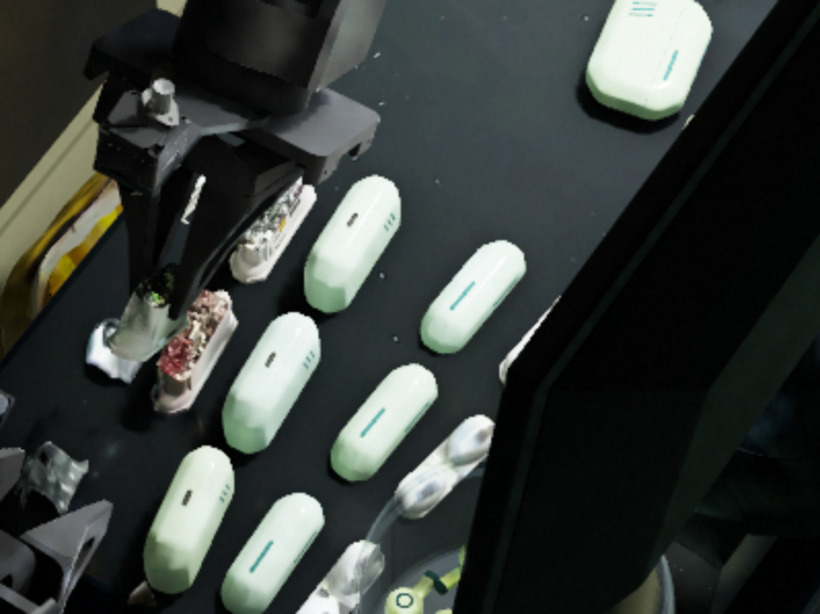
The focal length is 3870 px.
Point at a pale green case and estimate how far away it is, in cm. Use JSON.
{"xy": [646, 40], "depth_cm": 167.0}
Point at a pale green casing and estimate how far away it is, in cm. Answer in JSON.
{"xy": [241, 584], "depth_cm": 156.3}
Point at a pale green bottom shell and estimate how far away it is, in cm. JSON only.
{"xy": [198, 506], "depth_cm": 156.1}
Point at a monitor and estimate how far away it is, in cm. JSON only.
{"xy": [777, 270], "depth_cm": 123.5}
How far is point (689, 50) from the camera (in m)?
1.669
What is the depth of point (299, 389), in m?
1.612
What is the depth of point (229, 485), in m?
1.582
